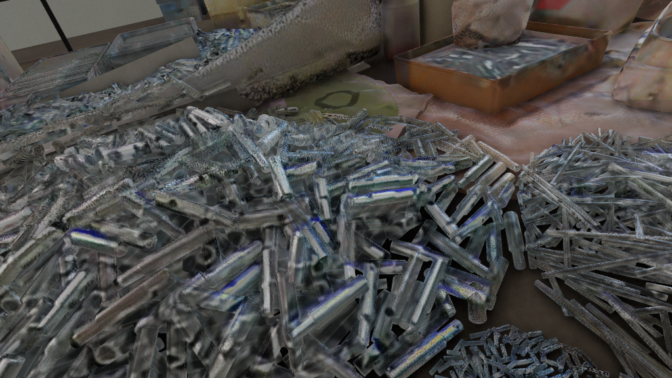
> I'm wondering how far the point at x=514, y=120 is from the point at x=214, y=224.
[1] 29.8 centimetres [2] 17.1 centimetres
[1] 29.8 centimetres
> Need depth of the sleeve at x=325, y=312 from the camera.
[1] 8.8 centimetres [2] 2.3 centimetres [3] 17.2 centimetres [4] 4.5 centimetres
[3] 17.2 centimetres
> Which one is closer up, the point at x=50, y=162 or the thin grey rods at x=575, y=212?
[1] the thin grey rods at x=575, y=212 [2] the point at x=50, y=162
[1] the thin grey rods at x=575, y=212
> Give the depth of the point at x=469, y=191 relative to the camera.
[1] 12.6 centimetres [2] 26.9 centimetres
[2] 26.9 centimetres
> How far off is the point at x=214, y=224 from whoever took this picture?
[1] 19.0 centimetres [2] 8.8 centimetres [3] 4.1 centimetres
[1] 19.0 centimetres
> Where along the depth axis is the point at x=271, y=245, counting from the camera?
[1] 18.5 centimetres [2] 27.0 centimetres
[1] 18.5 centimetres
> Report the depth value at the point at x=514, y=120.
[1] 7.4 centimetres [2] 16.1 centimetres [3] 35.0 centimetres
[3] 35.0 centimetres
